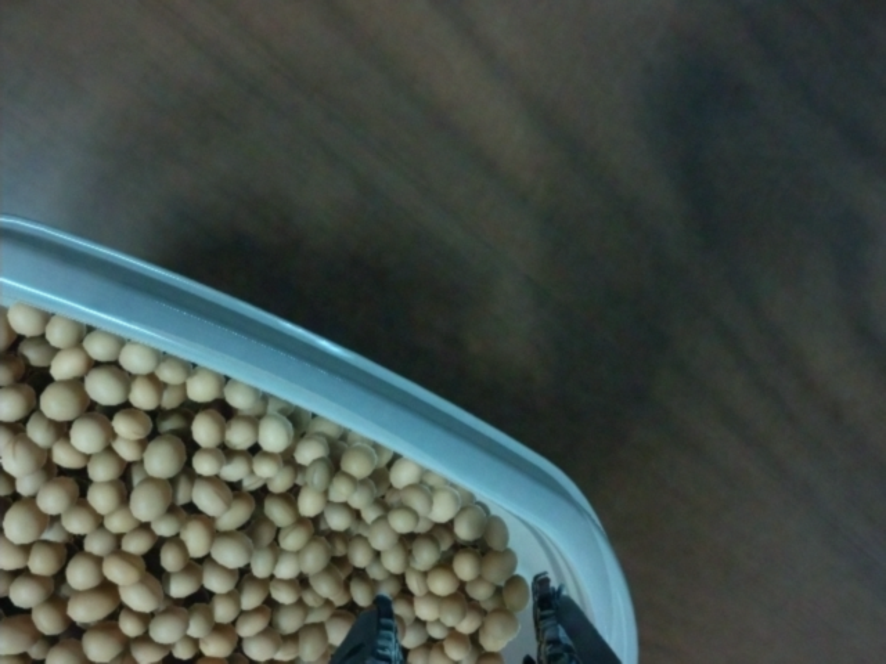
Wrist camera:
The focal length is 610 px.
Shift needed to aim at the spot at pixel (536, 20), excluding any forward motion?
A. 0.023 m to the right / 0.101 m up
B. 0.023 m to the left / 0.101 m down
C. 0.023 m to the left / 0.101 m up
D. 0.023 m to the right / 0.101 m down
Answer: A
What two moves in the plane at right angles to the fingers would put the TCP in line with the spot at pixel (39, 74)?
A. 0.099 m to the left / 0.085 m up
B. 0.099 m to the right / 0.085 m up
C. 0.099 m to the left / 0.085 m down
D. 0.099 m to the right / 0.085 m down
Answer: A
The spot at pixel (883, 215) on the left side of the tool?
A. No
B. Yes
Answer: A
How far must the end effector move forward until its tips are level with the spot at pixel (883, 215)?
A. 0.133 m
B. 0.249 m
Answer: A
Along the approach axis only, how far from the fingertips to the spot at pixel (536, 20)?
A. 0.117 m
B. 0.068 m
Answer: A
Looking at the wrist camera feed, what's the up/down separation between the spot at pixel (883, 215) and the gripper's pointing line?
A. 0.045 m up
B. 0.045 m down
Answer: A
